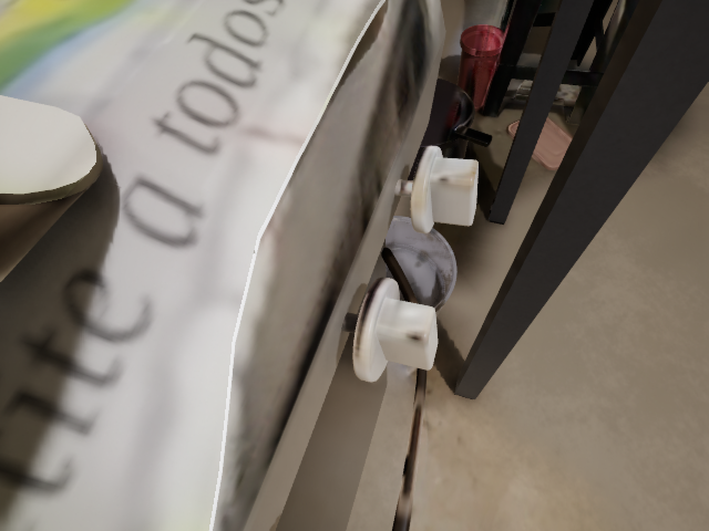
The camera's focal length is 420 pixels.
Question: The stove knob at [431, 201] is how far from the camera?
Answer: 0.18 m

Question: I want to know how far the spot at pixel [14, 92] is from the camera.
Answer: 0.07 m

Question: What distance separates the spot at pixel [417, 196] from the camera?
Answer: 0.16 m

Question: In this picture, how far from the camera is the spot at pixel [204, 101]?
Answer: 0.07 m

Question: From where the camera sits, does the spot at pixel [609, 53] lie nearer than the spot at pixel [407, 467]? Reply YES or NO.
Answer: NO

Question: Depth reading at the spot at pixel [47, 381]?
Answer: 0.05 m

